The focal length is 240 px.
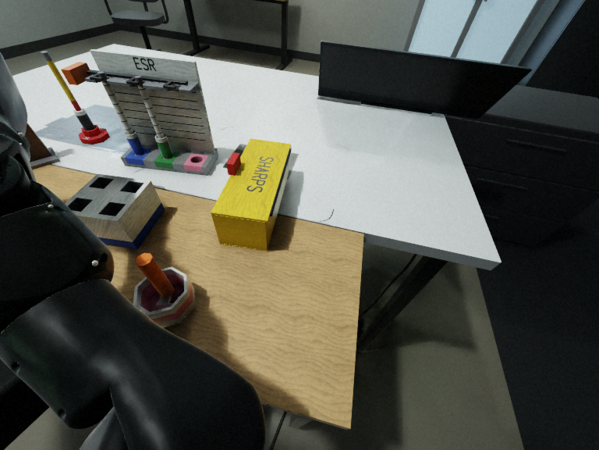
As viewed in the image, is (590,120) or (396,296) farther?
(590,120)

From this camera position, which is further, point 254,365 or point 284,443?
point 284,443

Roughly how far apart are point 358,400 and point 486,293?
2.775ft

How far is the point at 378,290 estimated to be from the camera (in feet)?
3.91

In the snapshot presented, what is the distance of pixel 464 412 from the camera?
889mm

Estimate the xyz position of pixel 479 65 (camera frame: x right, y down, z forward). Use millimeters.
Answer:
(461, -409, 623)

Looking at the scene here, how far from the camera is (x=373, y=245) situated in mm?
1375

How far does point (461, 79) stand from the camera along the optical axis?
0.67 meters

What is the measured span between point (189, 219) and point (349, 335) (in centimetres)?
32.8

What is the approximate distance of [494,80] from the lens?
65.4cm

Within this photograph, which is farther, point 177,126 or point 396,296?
point 396,296

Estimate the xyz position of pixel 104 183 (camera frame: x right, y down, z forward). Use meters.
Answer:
(-0.322, -0.069, 0.400)

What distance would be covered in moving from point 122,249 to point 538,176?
158.1 centimetres

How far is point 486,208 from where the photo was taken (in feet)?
4.25

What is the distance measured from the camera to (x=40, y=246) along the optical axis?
160 millimetres

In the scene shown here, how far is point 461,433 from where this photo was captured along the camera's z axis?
849 mm

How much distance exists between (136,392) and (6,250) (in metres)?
0.12
